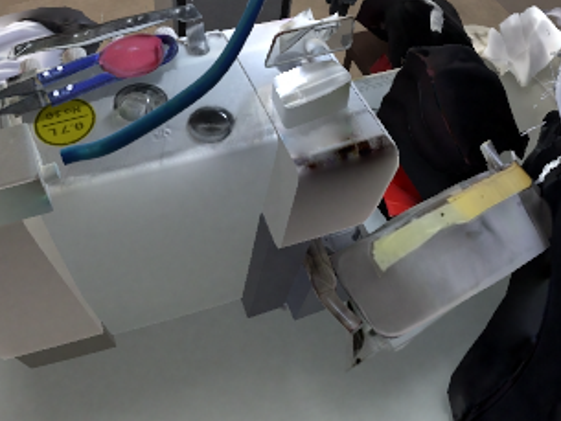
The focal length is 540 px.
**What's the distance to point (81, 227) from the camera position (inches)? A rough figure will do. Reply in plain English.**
The z-distance from the camera to point (81, 227) is 11 in.

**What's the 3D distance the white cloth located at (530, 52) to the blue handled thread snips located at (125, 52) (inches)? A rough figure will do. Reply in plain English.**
Between the white cloth located at (530, 52) and the blue handled thread snips located at (125, 52), the distance is 24 in.

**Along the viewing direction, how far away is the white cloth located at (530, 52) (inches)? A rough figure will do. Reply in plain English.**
The white cloth located at (530, 52) is at a depth of 27 in.

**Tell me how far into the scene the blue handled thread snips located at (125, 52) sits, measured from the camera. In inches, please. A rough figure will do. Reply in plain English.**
From the viewpoint of this photo, the blue handled thread snips located at (125, 52) is 11 in away.

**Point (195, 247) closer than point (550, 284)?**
yes

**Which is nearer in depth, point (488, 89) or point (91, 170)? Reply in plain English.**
Weighing point (488, 89) against point (91, 170) for camera distance, the nearer is point (91, 170).

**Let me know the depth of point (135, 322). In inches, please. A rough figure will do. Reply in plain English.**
Point (135, 322) lies at roughly 17 in from the camera.

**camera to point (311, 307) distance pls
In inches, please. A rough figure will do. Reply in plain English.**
Point (311, 307) has a depth from the camera of 19 in.

